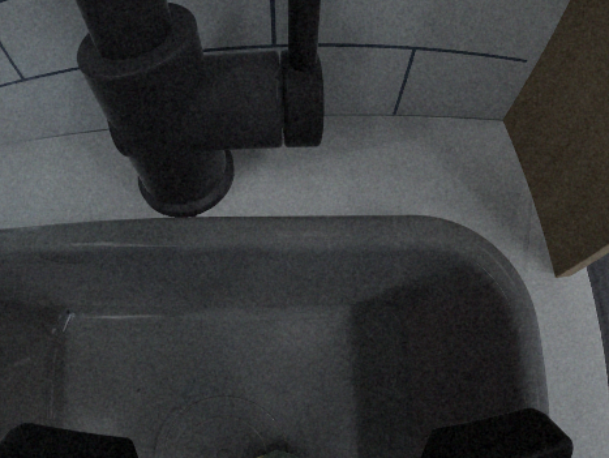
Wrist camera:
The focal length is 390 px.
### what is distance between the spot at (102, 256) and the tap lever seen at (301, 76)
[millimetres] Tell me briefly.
Looks like 91 mm.

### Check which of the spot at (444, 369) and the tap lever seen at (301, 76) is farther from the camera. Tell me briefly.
My answer is the spot at (444, 369).

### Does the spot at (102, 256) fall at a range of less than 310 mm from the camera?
yep

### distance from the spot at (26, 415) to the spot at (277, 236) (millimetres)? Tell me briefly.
roughly 153 mm

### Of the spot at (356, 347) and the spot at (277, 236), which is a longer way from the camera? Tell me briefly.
The more distant is the spot at (356, 347).

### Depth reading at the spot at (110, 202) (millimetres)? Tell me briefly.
Its depth is about 134 mm.

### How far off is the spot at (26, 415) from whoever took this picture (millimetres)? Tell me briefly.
About 139 mm from the camera.

